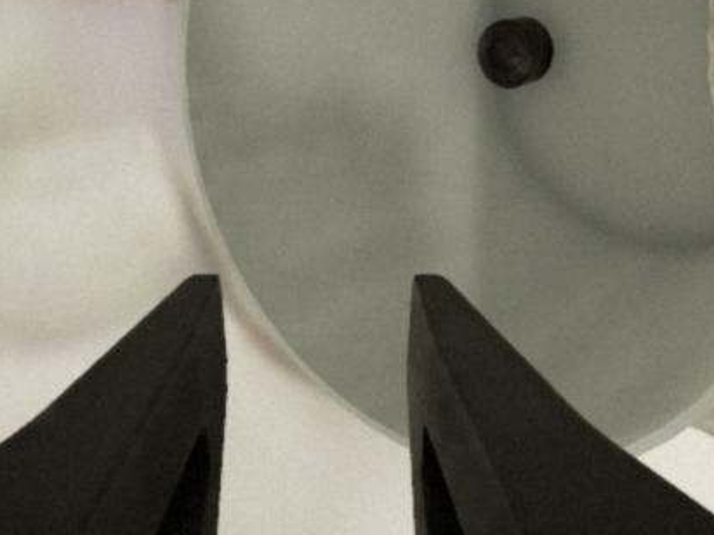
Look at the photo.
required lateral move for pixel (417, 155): right
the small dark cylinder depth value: 21.2 cm
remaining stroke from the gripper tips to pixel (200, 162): 8.1 cm
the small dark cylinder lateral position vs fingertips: right by 4.8 cm
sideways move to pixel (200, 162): left by 2.4 cm
